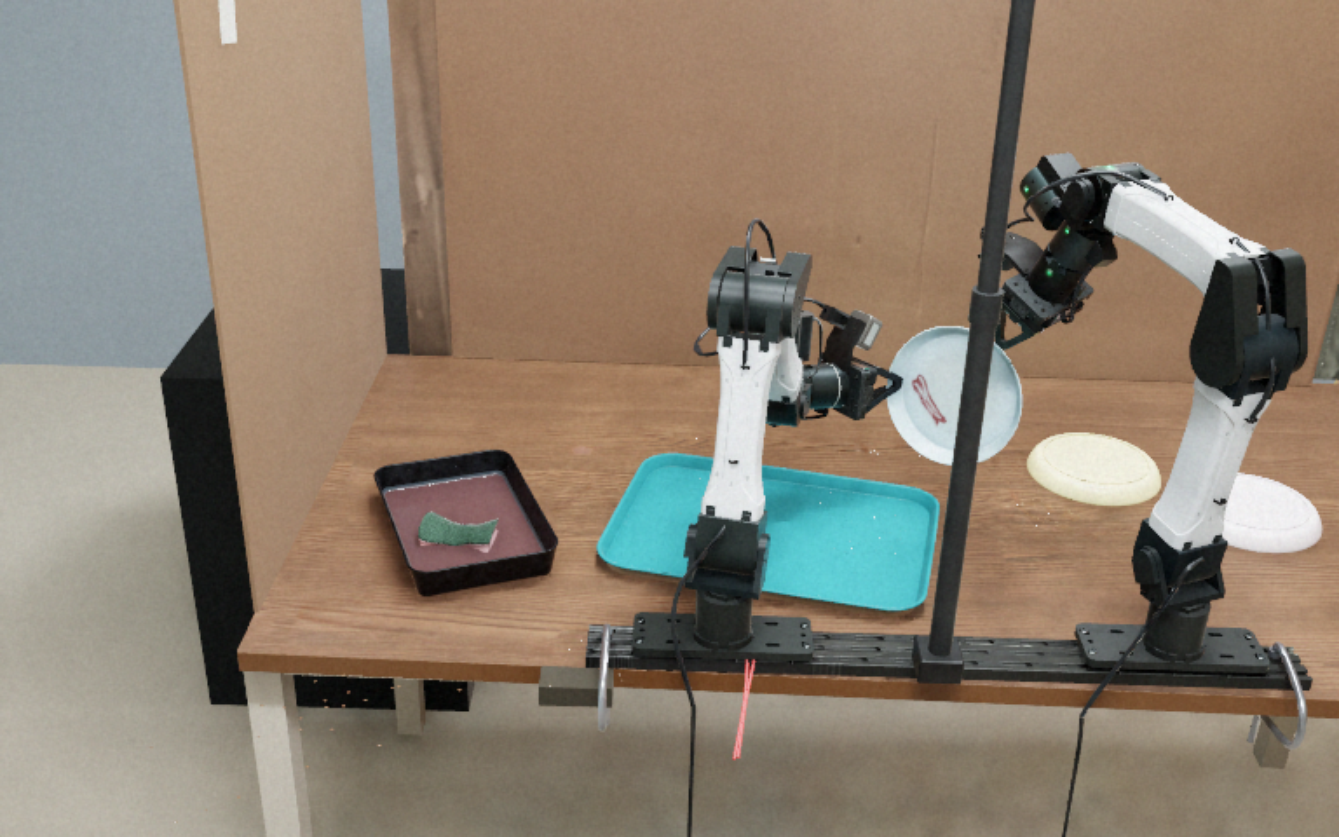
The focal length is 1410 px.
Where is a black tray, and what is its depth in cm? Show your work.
Location: (523, 541)
Opposite edges: (394, 533), (540, 506)
Apparent size = √((540 - 394)² + (533 - 506)²) = 148 px
Physical size ≈ 18.6 cm
Depth = focal length · physical size / apparent size = 1410 · 18.6 / 148 = 177.2 cm
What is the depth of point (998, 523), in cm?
185.2
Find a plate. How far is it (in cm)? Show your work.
Location: (1120, 483)
Opposite edges: (1028, 458), (1160, 480)
Apparent size = √((1160 - 1028)² + (480 - 458)²) = 134 px
Physical size ≈ 17.8 cm
Depth = focal length · physical size / apparent size = 1410 · 17.8 / 134 = 187.3 cm
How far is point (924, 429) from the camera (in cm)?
186.5
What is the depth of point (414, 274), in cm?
220.3
